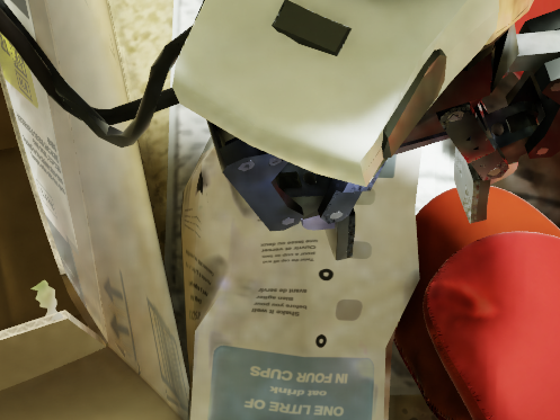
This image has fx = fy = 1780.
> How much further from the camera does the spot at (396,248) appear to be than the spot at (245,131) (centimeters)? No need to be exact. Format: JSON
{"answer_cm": 33}
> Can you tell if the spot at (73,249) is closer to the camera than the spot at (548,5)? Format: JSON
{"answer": true}
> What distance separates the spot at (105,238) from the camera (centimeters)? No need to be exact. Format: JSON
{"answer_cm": 73}
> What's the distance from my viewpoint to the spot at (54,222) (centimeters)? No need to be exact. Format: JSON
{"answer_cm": 65}
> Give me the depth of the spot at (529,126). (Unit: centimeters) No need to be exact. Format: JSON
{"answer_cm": 66}
